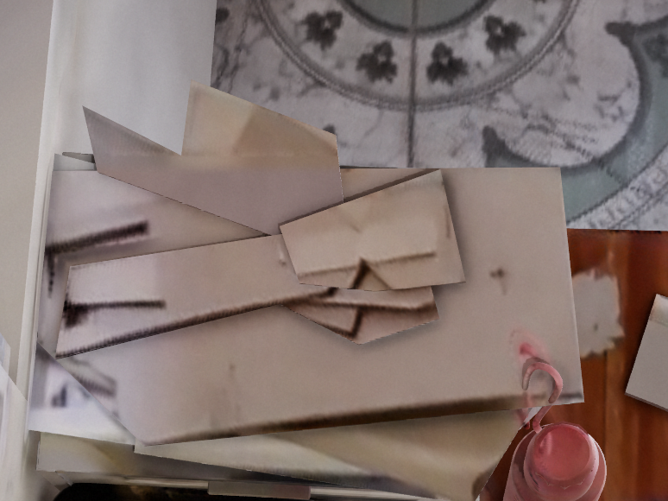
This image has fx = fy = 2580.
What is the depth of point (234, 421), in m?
1.726
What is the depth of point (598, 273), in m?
1.993
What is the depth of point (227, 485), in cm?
175.4
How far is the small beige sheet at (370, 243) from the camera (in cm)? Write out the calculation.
True span ≈ 11.2 cm
Edge pixels: (291, 262), (453, 225)
Apparent span = √((453 − 291)² + (262 − 225)²) = 166 px
Distance = focal length × true span / apparent span = 2580 × 11.2 / 166 = 174.1 cm
